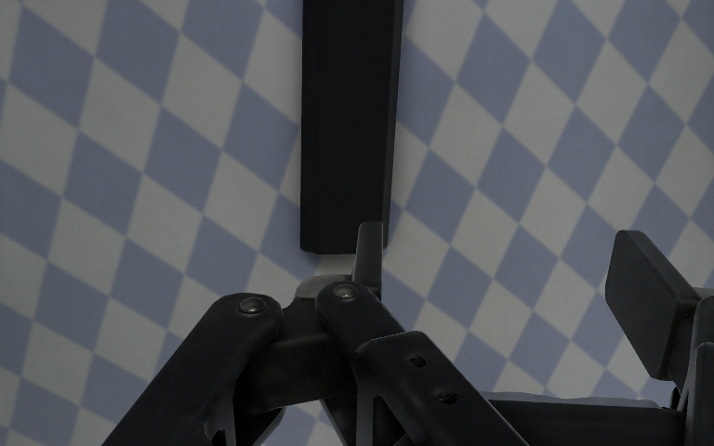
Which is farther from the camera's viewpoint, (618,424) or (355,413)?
(355,413)

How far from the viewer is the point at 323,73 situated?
0.862ft

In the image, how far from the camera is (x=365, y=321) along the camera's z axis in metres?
0.110

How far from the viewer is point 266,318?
11.2cm

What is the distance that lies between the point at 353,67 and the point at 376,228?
0.129m

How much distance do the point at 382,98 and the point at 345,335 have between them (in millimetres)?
181

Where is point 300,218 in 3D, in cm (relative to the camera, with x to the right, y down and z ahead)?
(-2.8, -0.2, 29.5)

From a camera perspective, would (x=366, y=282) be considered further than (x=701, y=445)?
Yes

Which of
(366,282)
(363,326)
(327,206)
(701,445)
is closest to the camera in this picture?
(701,445)

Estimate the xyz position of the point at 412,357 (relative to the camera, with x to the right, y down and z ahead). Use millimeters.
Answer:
(9, 21, 94)

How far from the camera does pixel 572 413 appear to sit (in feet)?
0.302

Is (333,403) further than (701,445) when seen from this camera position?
Yes

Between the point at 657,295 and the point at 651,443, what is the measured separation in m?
0.055

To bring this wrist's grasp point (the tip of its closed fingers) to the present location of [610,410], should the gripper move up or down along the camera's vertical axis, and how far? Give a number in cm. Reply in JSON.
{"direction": "down", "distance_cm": 2.2}

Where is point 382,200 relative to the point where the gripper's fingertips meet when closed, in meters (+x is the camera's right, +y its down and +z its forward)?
(-0.026, -0.018, 0.120)

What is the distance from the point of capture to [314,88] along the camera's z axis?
0.875 feet

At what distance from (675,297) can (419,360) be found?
0.214ft

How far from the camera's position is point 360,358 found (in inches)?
3.91

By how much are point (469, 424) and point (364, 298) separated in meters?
0.041

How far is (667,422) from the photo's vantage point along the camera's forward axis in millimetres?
90

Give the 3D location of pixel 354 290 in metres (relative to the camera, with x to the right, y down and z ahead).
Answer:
(0.000, 0.013, 0.119)

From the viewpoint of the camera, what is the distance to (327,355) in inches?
4.66

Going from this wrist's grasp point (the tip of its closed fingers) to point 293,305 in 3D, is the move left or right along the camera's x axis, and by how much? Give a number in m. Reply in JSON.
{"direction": "left", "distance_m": 0.052}

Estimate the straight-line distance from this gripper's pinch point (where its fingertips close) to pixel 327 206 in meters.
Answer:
0.128

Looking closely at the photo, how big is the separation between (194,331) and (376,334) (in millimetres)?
33

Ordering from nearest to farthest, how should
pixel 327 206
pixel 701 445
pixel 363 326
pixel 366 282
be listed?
pixel 701 445, pixel 363 326, pixel 366 282, pixel 327 206

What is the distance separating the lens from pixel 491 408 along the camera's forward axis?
8.4 centimetres
